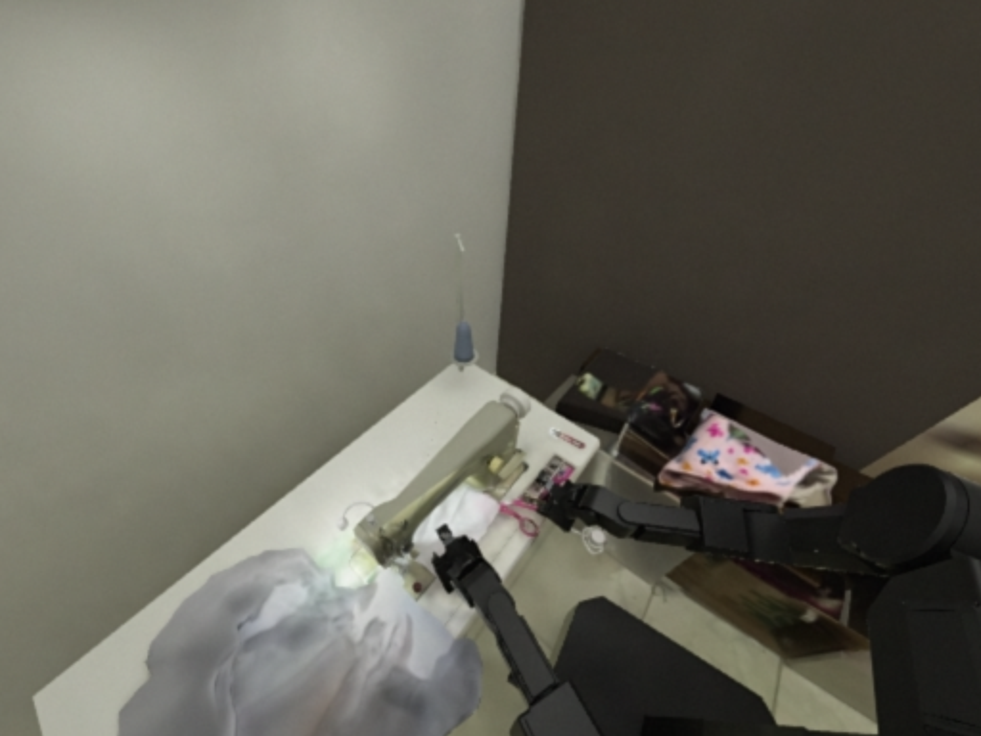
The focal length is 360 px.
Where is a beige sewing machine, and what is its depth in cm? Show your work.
Position in the image: (470, 468)
Edges: (361, 578), (503, 406)
Apparent span = √((503 - 361)² + (578 - 406)²) = 223 px
Physical span ≈ 50.7 cm
Distance from the camera = focal length × physical span / apparent span = 360 × 50.7 / 223 = 81.8 cm
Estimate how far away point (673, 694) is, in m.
1.054
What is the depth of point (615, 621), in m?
1.177
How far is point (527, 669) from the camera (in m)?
0.543
